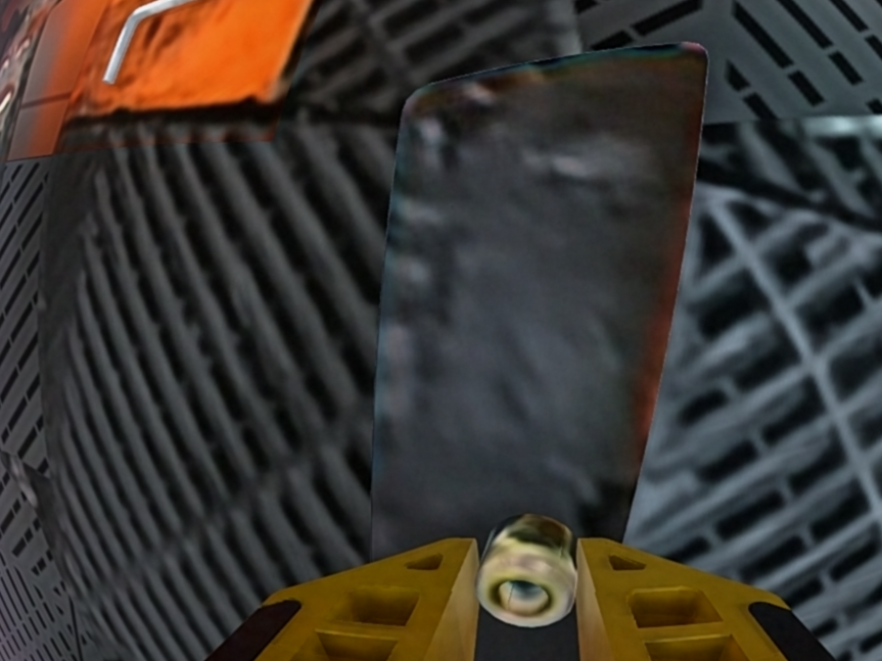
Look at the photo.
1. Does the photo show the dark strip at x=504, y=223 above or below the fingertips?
above
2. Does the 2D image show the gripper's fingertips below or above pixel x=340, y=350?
below
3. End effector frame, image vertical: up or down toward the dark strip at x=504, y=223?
up
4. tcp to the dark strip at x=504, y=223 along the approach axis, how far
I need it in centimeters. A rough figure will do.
5 cm
